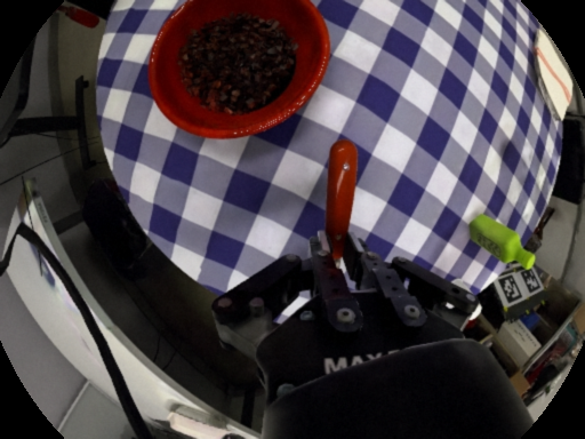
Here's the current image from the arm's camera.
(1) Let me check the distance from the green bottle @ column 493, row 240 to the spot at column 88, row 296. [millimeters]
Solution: I'd say 746 millimetres.
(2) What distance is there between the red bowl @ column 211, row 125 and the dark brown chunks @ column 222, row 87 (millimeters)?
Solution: Straight line: 47 millimetres.
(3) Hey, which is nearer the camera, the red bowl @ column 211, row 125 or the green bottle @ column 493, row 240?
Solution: Looks like the red bowl.
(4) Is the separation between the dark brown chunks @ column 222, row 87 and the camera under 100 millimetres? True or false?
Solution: false
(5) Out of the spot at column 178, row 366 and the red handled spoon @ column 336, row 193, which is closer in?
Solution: That's the red handled spoon @ column 336, row 193.
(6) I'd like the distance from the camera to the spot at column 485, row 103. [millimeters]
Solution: The camera is 191 millimetres from the spot at column 485, row 103.
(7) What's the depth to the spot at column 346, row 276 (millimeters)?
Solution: Around 276 millimetres.
